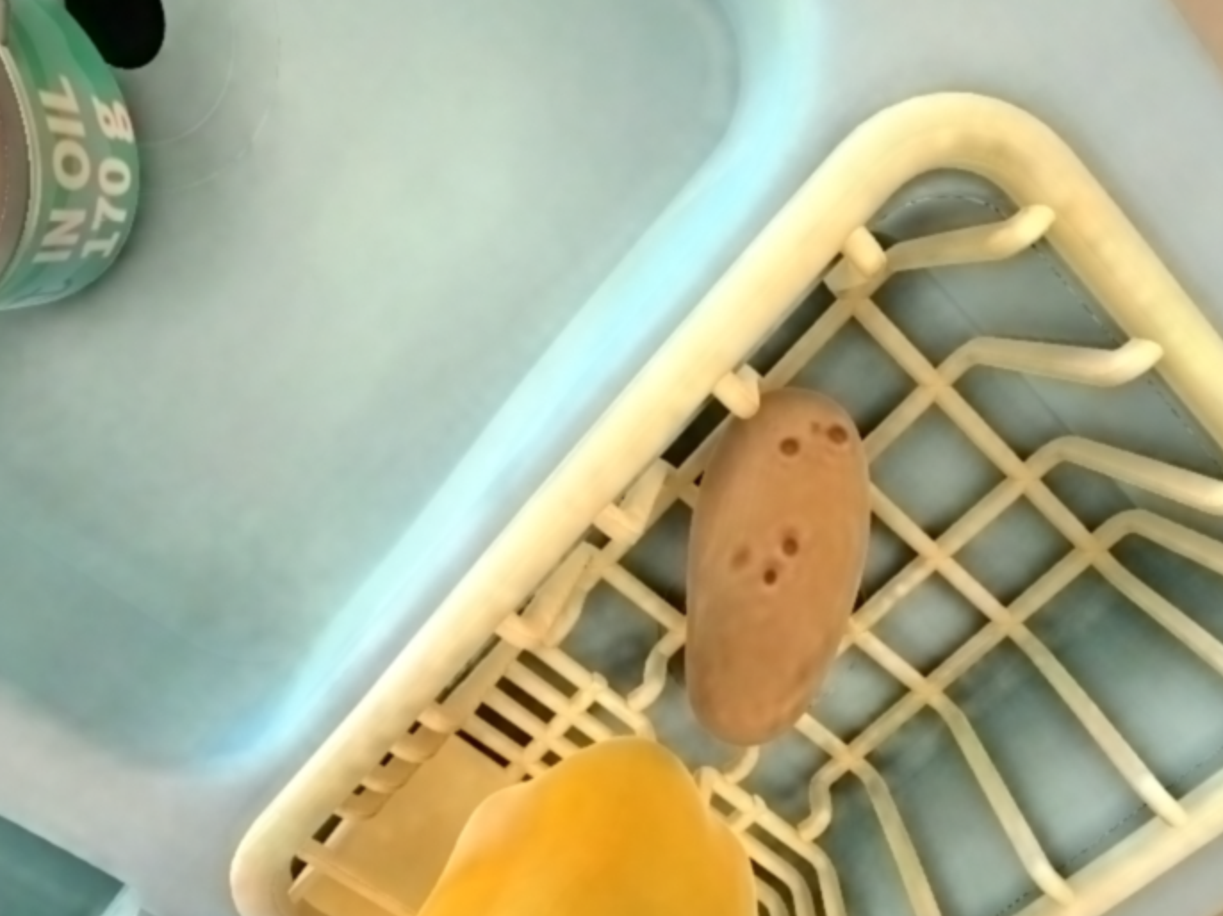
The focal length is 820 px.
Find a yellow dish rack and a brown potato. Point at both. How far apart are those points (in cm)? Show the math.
Yellow dish rack: at (995, 143), depth ~ 10.3 cm
Brown potato: at (797, 531), depth ~ 14.5 cm
Difference in the image plane ~ 5.0 cm
Depth difference = 14.5 - 10.3 = 4.2 cm
Total distance = sqrt(difference in the image plane**2 + depth difference**2) = sqrt(5.0**2 + 4.2**2) = 6.5 cm
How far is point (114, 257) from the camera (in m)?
0.161
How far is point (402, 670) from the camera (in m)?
0.131
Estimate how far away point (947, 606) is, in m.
0.196
